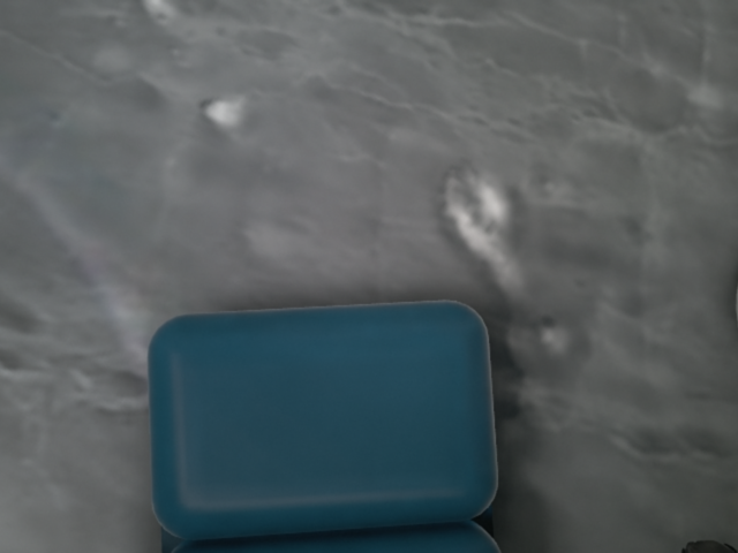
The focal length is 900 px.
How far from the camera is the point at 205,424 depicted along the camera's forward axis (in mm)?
103

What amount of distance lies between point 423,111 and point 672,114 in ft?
0.12

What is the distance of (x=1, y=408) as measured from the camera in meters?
0.13

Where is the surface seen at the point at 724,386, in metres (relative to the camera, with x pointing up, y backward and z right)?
(-0.016, -0.131, 0.052)

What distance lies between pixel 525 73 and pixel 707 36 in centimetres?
2.9

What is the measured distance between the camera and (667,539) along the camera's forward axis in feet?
0.42

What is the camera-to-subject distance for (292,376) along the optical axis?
0.10 metres

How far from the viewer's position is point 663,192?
0.13 metres

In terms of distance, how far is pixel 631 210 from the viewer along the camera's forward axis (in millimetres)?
133

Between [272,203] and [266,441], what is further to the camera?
[272,203]

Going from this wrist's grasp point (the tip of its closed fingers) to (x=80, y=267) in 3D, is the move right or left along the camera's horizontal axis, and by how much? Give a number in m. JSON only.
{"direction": "left", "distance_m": 0.041}

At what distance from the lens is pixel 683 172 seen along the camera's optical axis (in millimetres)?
135

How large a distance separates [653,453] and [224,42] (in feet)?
0.28

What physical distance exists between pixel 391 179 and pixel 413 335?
0.04 m

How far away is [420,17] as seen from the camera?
0.14 meters

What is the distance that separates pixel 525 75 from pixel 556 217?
0.02 meters

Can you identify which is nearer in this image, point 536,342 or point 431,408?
point 431,408

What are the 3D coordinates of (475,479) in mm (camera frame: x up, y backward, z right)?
(-23, -104, 12)

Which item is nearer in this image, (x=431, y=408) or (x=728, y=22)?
(x=431, y=408)

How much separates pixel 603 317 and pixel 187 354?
0.06m

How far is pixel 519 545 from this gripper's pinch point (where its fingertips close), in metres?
0.03

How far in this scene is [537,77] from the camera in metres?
0.14

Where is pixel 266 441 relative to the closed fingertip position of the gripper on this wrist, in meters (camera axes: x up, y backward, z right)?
(0.019, -0.002, -0.012)

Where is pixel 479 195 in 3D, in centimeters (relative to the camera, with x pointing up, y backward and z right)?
(1.2, -13.3, 1.6)
